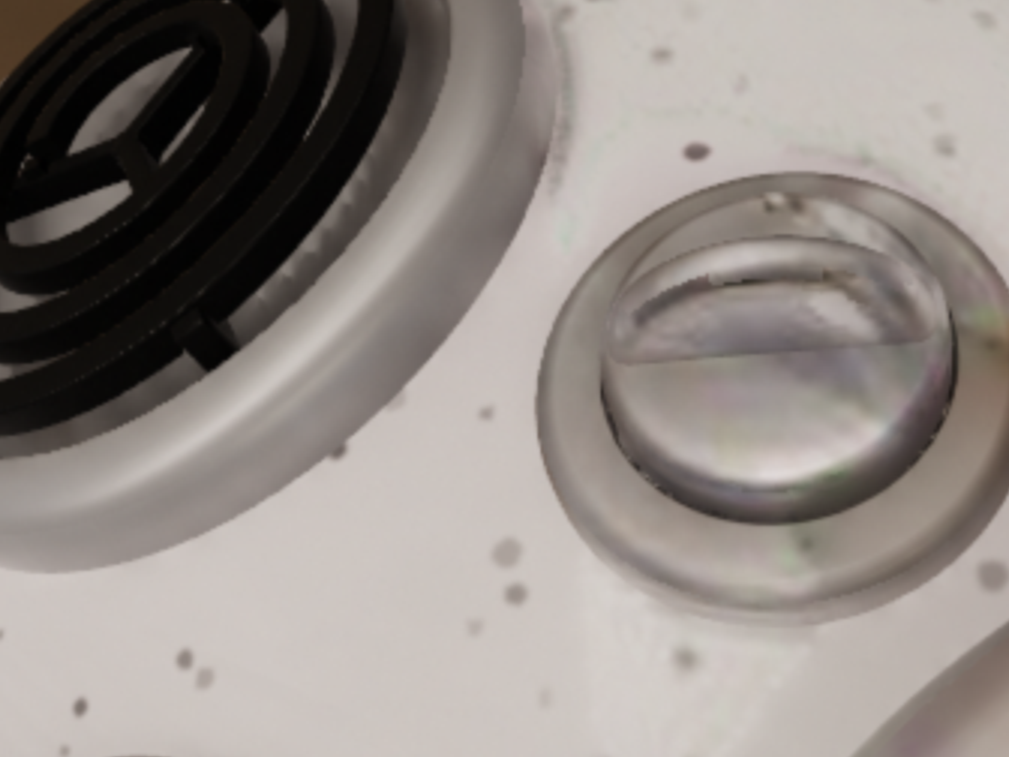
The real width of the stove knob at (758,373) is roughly three centimetres.
